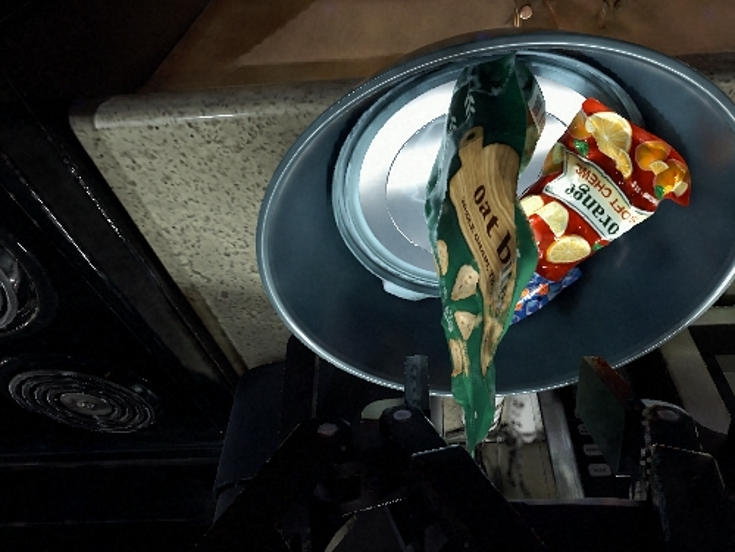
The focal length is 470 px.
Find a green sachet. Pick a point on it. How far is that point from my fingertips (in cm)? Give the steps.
Where the fingertips would meet: pixel (499, 376), depth: about 16.8 cm
Green sachet: pixel (481, 133), depth: about 22.1 cm
Forward = object depth - fingertip depth = 22.1 - 16.8 = 5.3 cm
Right of the fingertips: about 0.1 cm
Down from the fingertips: about -10.6 cm
Total distance = sqrt(forward^2 + right^2 + down^2) = sqrt(5.3^2 + 0.1^2 + (-10.6)^2) = 11.9 cm
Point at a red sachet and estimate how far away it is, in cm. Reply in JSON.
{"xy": [585, 174], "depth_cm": 31.3}
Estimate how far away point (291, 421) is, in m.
0.445
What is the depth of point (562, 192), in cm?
31.9
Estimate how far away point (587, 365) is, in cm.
15.4
